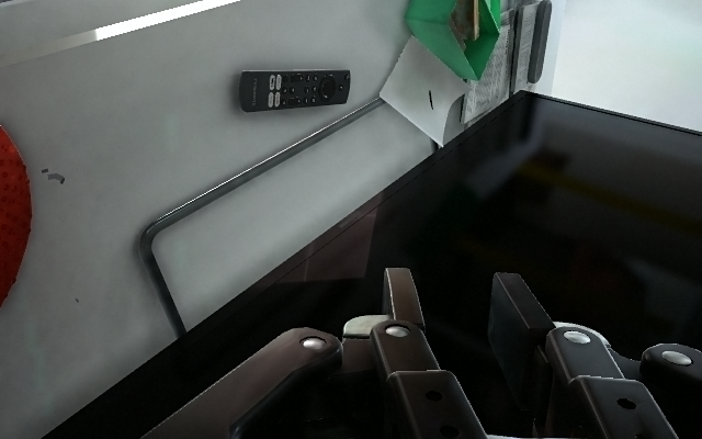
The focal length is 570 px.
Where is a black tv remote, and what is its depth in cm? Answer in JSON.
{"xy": [267, 93], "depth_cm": 54.0}
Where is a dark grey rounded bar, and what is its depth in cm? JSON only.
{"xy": [533, 64], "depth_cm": 98.9}
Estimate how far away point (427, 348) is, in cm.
11.6
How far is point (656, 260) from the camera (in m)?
0.594
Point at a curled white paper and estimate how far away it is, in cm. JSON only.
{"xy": [402, 82], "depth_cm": 73.3}
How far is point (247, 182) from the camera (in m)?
0.582
